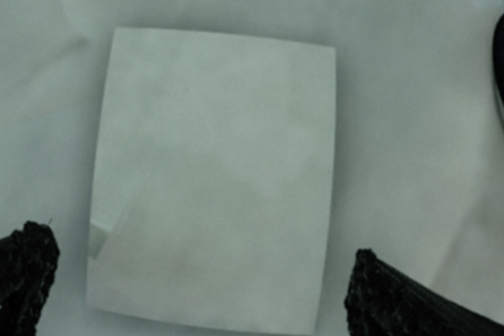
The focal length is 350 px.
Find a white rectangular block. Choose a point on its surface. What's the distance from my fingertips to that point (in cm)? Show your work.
Where the fingertips would meet: pixel (201, 261), depth ≈ 9.7 cm
White rectangular block: pixel (220, 187), depth ≈ 10.9 cm
Forward = object depth - fingertip depth = 10.9 - 9.7 = 1.2 cm
Right of the fingertips ≈ 0.6 cm
Down from the fingertips ≈ -2.0 cm
Total distance = sqrt(forward^2 + right^2 + down^2) = sqrt(1.2^2 + 0.6^2 + (-2.0)^2) = 2.4 cm
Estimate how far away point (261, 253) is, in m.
0.107
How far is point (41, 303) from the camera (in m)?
0.088
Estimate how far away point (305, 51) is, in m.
0.112
